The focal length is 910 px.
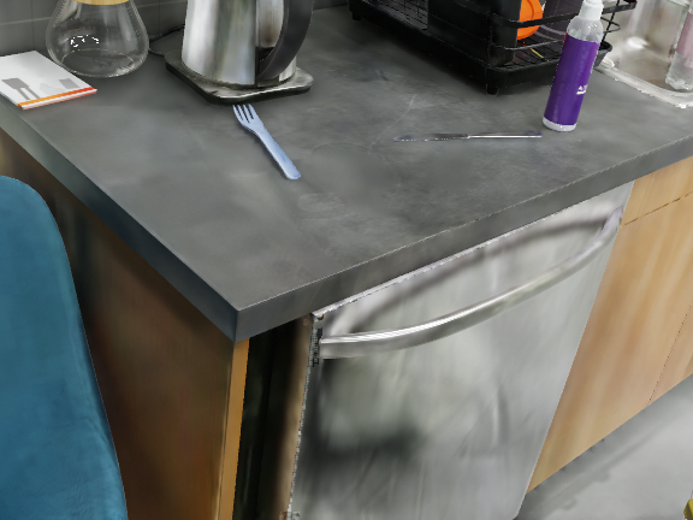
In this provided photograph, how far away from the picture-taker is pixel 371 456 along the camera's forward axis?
112.6cm

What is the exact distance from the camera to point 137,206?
37.42 inches

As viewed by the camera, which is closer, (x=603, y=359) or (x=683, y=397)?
(x=603, y=359)

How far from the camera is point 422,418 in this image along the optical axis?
1170mm

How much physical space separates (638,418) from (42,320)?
1464 millimetres

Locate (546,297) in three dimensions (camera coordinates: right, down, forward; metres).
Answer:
(0.276, 0.052, 1.249)

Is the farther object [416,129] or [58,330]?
[416,129]

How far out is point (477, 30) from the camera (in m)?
1.29

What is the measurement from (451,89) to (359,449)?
0.55 m

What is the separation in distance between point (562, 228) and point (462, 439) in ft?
1.11

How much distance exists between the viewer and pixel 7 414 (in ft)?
3.80

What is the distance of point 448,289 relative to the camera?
1.05 m

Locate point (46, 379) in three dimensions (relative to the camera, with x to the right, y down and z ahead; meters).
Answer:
(-0.374, 0.149, 1.139)

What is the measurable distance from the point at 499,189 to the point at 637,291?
0.57m

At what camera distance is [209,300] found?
0.86 meters

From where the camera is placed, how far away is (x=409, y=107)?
125.5 centimetres
